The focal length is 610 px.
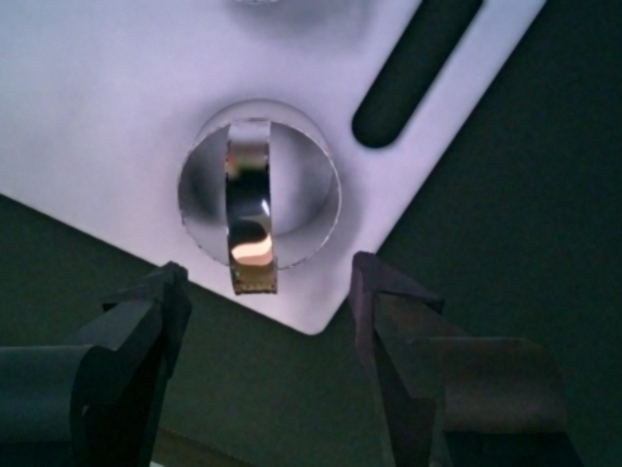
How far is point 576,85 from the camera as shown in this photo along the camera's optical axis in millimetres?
270

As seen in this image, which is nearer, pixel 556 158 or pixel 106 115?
pixel 106 115

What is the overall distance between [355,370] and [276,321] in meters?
0.051

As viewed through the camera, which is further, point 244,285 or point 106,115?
point 106,115

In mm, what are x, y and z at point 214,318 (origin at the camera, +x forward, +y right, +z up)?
(309, -49, -43)

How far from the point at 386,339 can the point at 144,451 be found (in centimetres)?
5.9

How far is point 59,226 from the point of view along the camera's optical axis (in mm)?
285

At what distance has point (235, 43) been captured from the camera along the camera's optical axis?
0.246m

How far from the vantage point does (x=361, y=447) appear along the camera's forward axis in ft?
1.140

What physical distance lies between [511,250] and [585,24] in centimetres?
10.5

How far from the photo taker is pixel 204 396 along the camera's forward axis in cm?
32.9

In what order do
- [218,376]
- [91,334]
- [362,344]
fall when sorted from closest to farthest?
1. [91,334]
2. [362,344]
3. [218,376]

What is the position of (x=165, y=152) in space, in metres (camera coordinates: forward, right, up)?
(0.263, -0.063, 0.035)

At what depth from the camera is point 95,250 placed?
0.954ft

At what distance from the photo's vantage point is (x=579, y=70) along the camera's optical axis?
0.877 feet

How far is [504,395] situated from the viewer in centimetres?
9.7

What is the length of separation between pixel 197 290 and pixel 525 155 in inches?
6.56

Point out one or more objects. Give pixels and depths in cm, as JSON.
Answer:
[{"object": "cookie cutter", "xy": [246, 237], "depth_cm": 19.6}]
